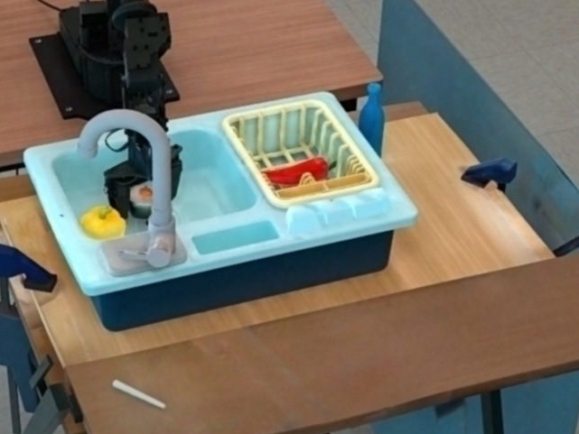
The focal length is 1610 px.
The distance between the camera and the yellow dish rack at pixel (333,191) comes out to 6 feet.
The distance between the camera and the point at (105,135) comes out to 6 feet.
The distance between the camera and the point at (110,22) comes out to 7 feet.
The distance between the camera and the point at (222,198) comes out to 6 feet.
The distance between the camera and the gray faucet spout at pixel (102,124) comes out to 5 feet.
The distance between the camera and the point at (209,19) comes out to 8 feet.
